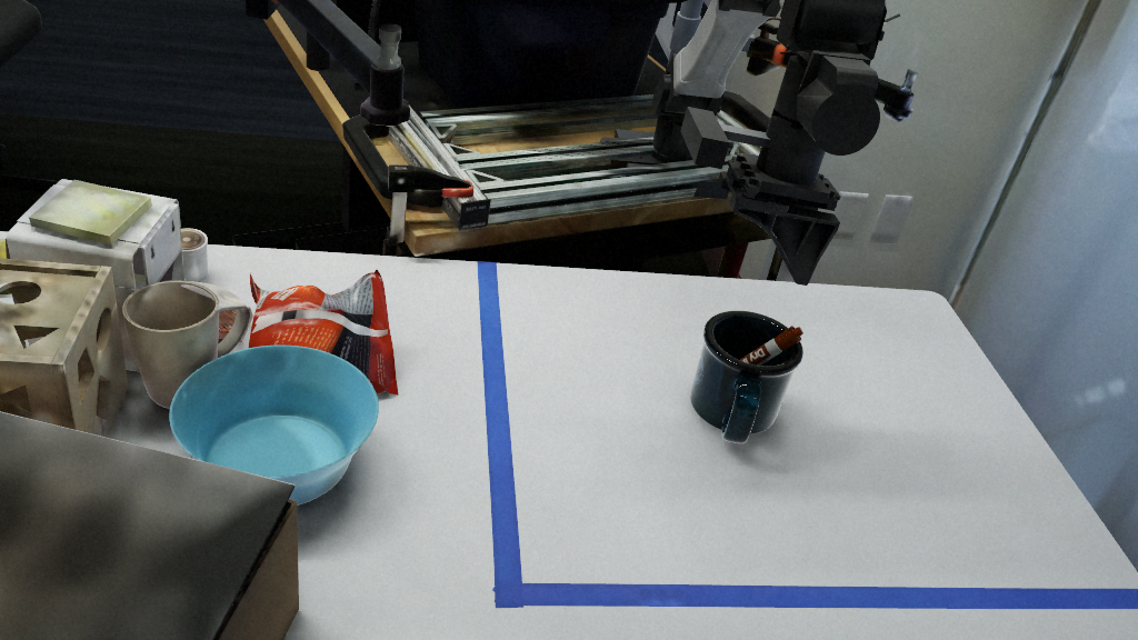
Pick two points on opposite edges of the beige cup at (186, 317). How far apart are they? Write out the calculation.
Actual size: about 10.5 cm
Edges: (136, 363), (220, 286)
Size in pixels = sqrt((220 - 136)^2 + (363 - 286)^2) = 114 px
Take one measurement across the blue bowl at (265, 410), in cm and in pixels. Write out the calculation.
Actual size: about 16.4 cm
Edges: (192, 374), (357, 448)
Size in pixels = sqrt((357 - 192)^2 + (448 - 374)^2) = 181 px
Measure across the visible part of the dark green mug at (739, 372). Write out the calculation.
Actual size: about 13.2 cm
Edges: (716, 427), (765, 315)
Size in pixels = sqrt((765 - 716)^2 + (427 - 315)^2) = 122 px
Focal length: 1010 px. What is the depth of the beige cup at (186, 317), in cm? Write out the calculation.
Distance = focal length * actual size / size in pixels = 1010 * 10.5 / 114 = 93.0 cm
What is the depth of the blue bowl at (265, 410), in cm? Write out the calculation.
Distance = focal length * actual size / size in pixels = 1010 * 16.4 / 181 = 91.5 cm
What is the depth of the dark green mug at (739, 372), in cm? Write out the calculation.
Distance = focal length * actual size / size in pixels = 1010 * 13.2 / 122 = 109.3 cm
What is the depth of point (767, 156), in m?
0.929
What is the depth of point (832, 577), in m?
0.925
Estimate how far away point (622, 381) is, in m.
1.109
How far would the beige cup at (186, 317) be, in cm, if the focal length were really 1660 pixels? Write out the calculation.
Distance = focal length * actual size / size in pixels = 1660 * 10.5 / 114 = 152.9 cm
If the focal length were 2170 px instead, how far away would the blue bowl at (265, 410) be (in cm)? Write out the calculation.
Distance = focal length * actual size / size in pixels = 2170 * 16.4 / 181 = 196.6 cm
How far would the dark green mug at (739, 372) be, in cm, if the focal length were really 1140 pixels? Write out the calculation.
Distance = focal length * actual size / size in pixels = 1140 * 13.2 / 122 = 123.3 cm
